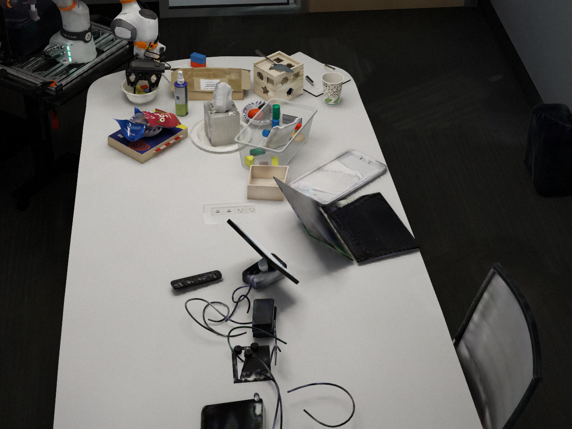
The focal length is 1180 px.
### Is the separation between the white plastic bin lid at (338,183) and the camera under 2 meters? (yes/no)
no

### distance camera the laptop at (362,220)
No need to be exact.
about 4.1 meters

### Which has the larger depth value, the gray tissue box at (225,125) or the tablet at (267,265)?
the gray tissue box

